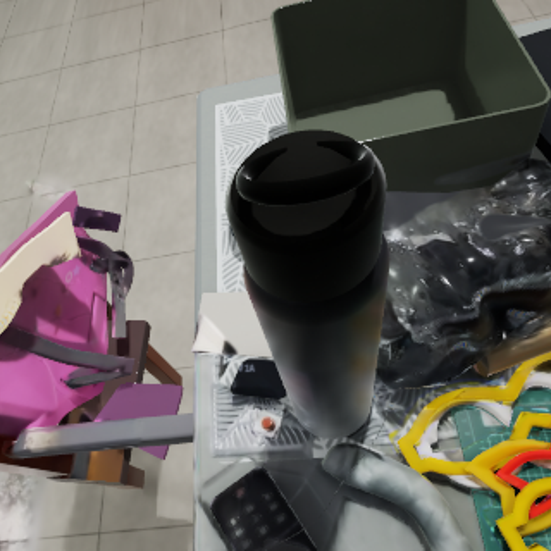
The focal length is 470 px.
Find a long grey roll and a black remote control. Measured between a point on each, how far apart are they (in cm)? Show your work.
Long grey roll: at (372, 476), depth ≈ 34.3 cm
Black remote control: at (245, 512), depth ≈ 35.5 cm
Gap across the image ≈ 9.9 cm
Depth gap = 35.5 − 34.3 = 1.2 cm
Total distance = √(gap across the image² + depth gap²) = √(9.9² + 1.2²) = 10.0 cm
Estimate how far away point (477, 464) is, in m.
0.346
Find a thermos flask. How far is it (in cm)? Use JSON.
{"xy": [333, 377], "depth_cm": 25.1}
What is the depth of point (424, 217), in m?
0.369
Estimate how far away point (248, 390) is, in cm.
40.3
